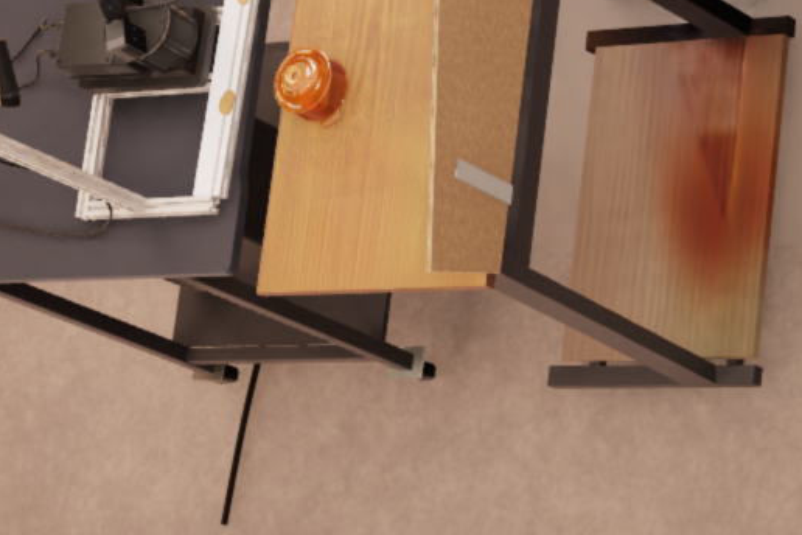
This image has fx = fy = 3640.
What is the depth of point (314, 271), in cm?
452.2
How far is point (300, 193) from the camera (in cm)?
457.0
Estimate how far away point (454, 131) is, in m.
4.327
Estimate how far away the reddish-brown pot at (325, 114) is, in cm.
462.7
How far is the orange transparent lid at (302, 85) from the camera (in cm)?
467.2
